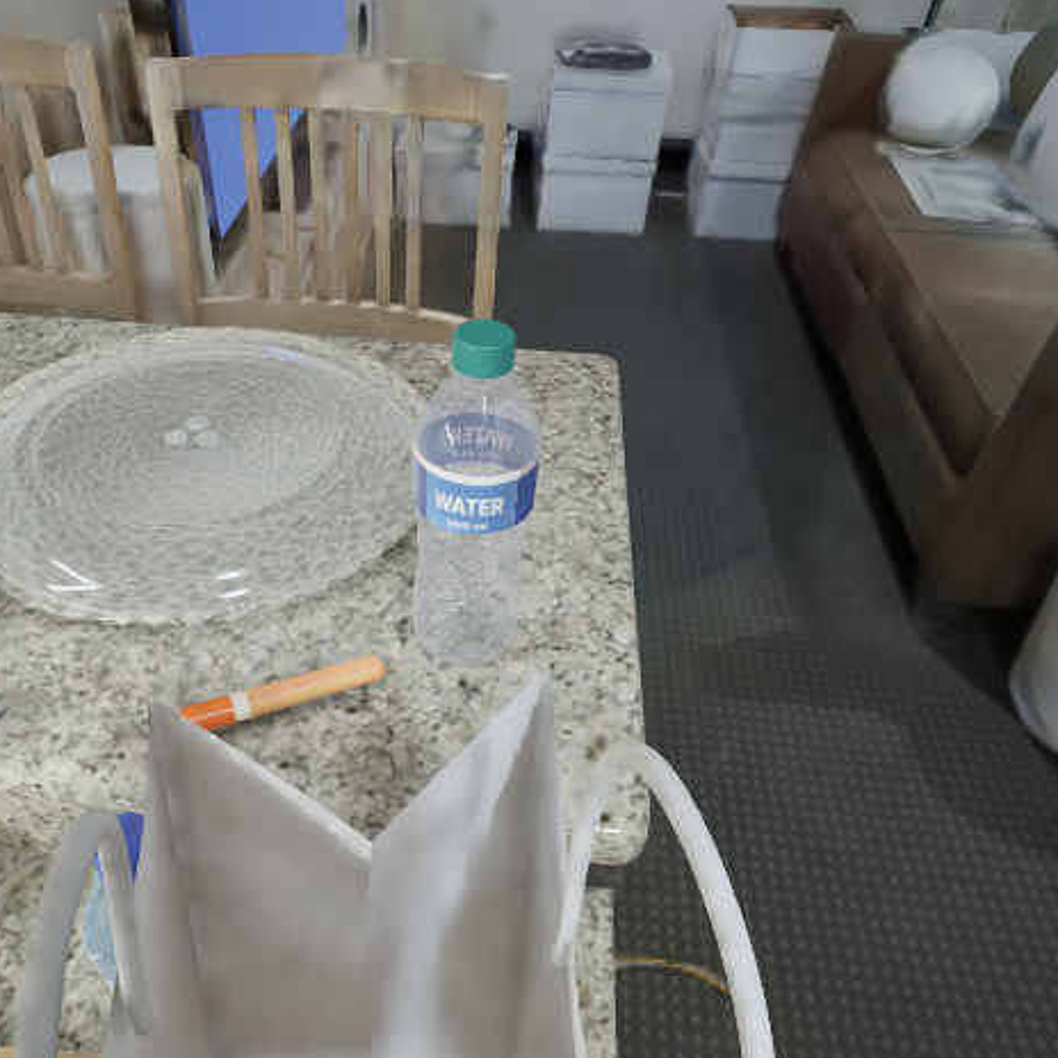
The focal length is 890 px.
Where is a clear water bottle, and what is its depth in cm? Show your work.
Pixel: (482, 493)
Endpoints: (417, 517), (529, 517)
Apparent size = 529 - 417 = 112 px
Real size ~ 5.8 cm
Depth = focal length * real size / apparent size = 890 * 5.8 / 112 = 46.1 cm
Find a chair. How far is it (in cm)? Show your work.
Pixel: (188, 76)
Endpoints: (159, 182), (499, 206)
Apparent size = sqrt((499 - 159)**2 + (206 - 182)**2) = 341 px
Real size ~ 46.1 cm
Depth = focal length * real size / apparent size = 890 * 46.1 / 341 = 120.3 cm
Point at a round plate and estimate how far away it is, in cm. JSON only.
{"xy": [117, 475], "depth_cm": 61.4}
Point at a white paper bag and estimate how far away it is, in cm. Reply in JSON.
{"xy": [283, 967], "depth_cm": 31.4}
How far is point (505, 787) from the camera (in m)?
0.275
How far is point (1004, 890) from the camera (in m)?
1.505
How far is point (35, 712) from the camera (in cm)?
51.1
